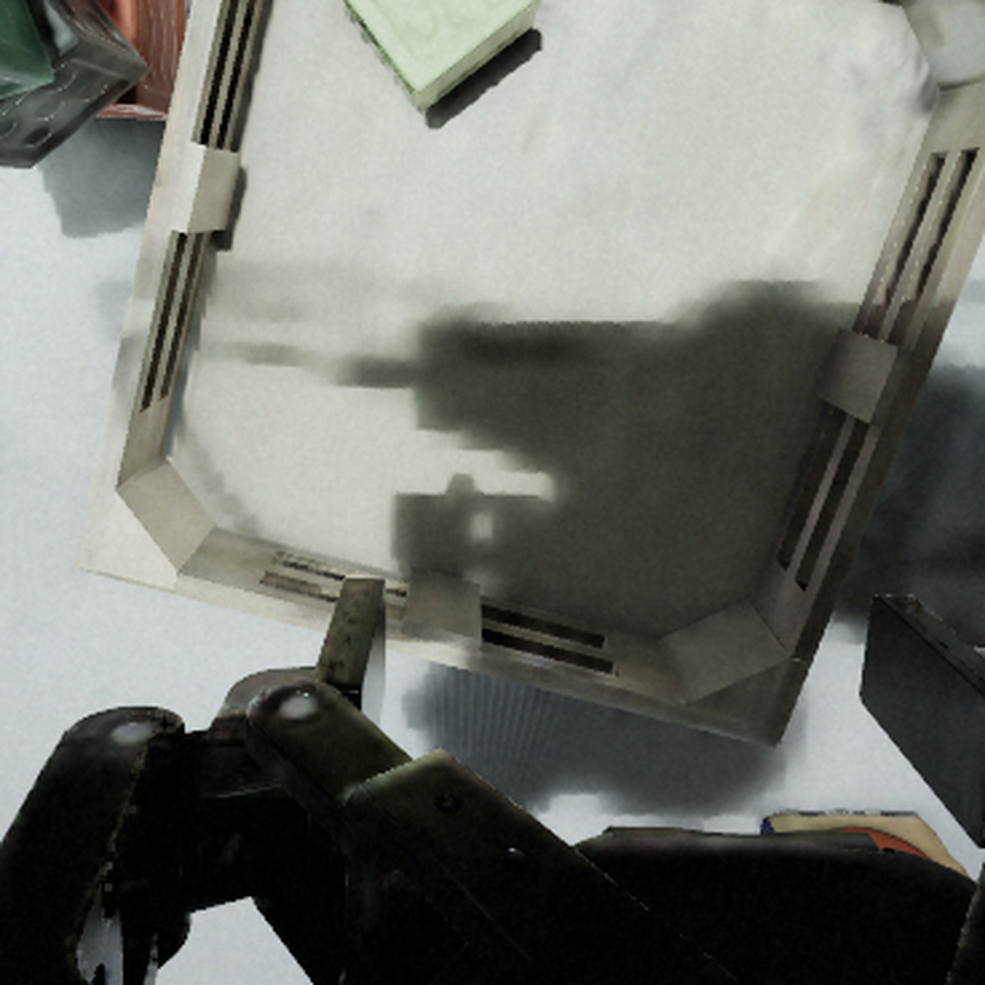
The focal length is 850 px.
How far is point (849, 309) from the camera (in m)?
0.343
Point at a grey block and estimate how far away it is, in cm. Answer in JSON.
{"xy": [86, 52], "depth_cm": 23.0}
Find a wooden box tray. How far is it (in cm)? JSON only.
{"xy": [560, 400], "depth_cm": 34.9}
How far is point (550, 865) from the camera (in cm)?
7.3
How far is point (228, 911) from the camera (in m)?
0.399
